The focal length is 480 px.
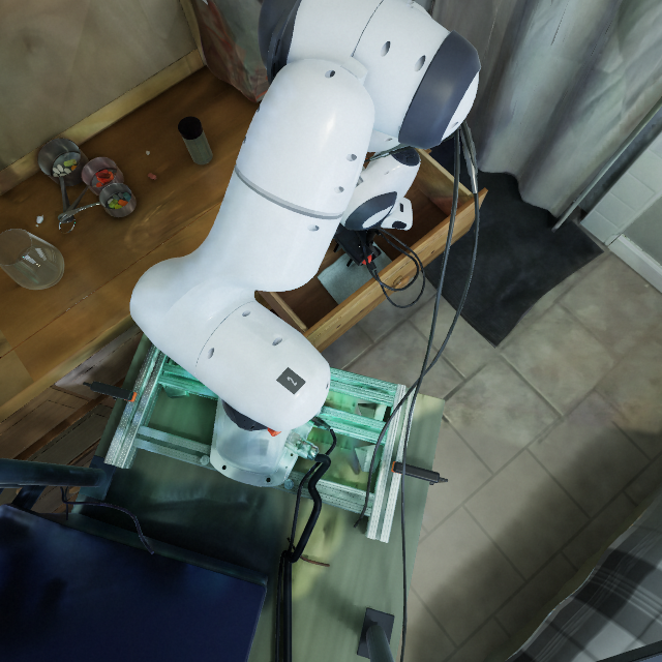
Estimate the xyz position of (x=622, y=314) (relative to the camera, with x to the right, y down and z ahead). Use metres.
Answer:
(1.063, -0.059, 1.758)

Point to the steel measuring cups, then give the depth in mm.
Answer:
(83, 170), 939 mm

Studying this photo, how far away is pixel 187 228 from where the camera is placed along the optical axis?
92.7 centimetres

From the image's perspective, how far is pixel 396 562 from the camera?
2.710ft

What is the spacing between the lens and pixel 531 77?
1.482 meters

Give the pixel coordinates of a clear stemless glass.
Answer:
(34, 272)

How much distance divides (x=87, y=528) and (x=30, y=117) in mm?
742

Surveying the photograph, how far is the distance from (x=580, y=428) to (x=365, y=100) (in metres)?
1.576

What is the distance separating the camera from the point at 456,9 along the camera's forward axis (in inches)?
61.86

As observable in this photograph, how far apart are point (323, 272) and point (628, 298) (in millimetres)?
1283

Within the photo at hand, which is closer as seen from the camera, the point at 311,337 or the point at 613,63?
the point at 311,337

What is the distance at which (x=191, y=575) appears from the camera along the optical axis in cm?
66.0

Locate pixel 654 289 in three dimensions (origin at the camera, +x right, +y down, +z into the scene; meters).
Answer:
(1.198, -0.155, 1.786)

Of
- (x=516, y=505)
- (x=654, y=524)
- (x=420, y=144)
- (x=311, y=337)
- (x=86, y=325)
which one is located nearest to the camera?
(x=420, y=144)

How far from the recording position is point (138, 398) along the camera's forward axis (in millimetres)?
896

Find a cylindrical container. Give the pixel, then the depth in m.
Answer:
(202, 148), 0.930 m

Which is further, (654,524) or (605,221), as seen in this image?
(605,221)

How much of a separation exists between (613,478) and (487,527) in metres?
0.451

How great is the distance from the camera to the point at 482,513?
5.121 feet

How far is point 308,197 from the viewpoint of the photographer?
0.407 metres
